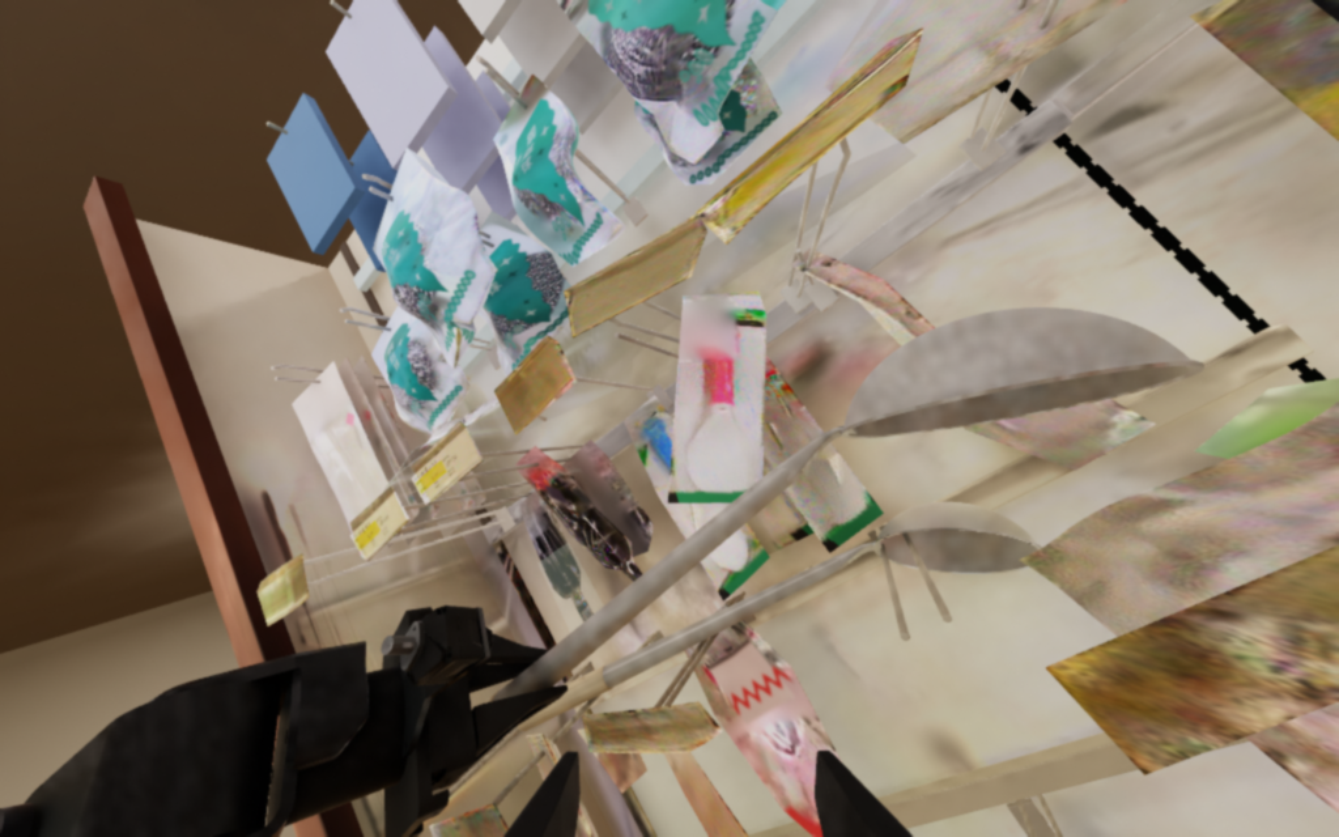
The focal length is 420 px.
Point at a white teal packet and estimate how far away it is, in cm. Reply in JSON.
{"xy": [449, 260], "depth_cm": 35.9}
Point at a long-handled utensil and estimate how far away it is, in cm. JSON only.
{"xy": [972, 527], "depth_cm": 32.4}
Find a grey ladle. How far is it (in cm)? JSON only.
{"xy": [1058, 372], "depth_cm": 13.5}
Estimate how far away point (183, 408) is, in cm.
51.5
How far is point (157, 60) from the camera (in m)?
1.122
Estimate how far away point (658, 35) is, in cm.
30.3
